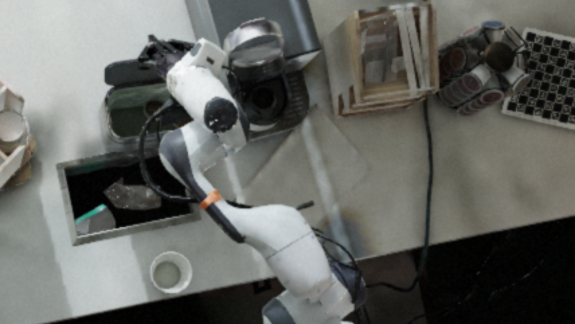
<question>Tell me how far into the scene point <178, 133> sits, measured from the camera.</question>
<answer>Approx. 14.1 feet.</answer>
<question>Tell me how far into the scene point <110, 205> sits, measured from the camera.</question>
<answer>Approx. 16.7 feet.</answer>
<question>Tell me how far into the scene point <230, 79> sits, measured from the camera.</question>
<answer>Approx. 14.9 feet.</answer>
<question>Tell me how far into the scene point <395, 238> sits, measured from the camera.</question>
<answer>Approx. 16.0 feet.</answer>
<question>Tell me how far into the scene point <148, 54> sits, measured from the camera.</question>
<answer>Approx. 14.6 feet.</answer>
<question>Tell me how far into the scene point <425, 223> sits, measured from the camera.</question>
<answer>Approx. 16.0 feet.</answer>
